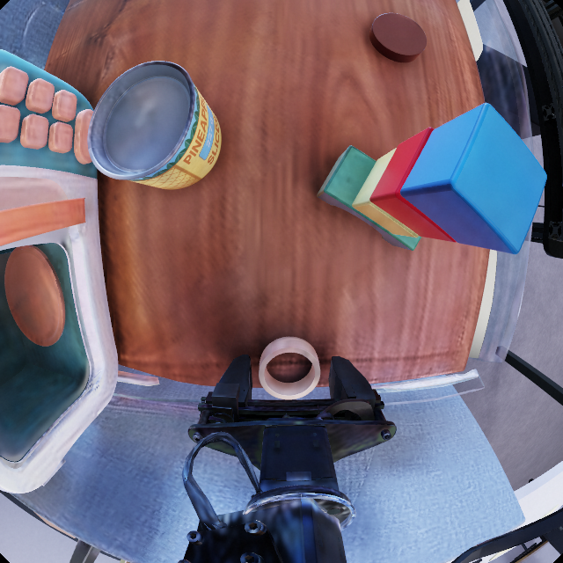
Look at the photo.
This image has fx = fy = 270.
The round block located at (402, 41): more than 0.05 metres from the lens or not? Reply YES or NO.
YES
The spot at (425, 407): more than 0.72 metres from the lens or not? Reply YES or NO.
NO
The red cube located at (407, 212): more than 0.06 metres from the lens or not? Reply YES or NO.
YES
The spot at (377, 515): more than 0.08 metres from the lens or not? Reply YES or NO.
YES
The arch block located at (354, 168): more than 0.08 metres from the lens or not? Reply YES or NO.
YES
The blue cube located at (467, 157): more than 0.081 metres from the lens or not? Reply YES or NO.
NO
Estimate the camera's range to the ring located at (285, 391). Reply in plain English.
The distance between the lens and the ring located at (285, 391) is 0.179 metres.
